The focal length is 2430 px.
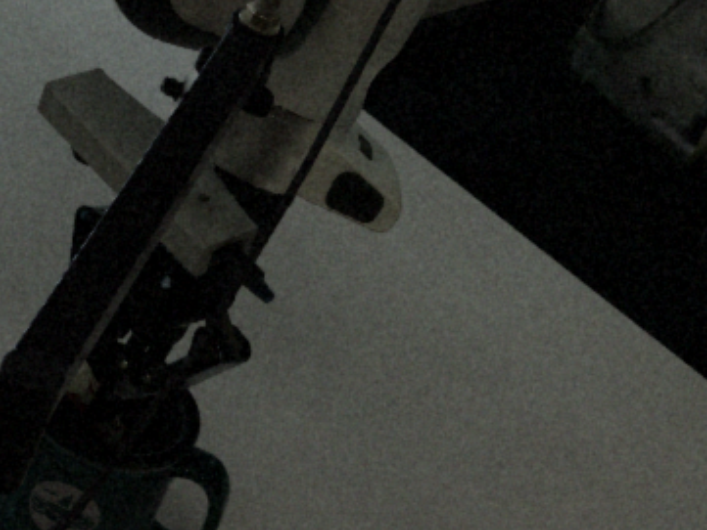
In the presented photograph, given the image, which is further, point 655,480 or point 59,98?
point 655,480

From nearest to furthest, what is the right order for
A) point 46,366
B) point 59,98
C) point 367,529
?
point 46,366
point 59,98
point 367,529

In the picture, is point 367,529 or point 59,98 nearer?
point 59,98

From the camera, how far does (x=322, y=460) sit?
1.55 m

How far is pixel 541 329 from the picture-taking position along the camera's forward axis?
1766mm

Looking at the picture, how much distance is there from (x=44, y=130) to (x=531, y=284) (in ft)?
1.24

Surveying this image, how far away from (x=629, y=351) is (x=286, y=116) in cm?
61.3

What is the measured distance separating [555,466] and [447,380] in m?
0.10

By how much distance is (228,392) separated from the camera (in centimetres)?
157.1

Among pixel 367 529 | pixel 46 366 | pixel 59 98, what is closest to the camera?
pixel 46 366

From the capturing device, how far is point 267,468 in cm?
152.5

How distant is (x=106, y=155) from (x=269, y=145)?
0.09m

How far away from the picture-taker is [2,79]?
1760mm

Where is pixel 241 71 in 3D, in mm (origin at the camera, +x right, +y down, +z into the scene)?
(-47, -81, 1016)

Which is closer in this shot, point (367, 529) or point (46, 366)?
point (46, 366)

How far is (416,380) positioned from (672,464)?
192 millimetres

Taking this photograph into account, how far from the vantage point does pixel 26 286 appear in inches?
62.14

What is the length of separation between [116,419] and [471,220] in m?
0.53

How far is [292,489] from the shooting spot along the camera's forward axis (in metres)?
1.52

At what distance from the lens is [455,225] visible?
6.014 ft

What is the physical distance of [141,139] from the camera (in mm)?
1225

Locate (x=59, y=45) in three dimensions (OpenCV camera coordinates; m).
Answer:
(-0.222, -0.165, 1.824)

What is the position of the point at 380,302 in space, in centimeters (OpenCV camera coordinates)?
(1.9, 2.6, 171.6)
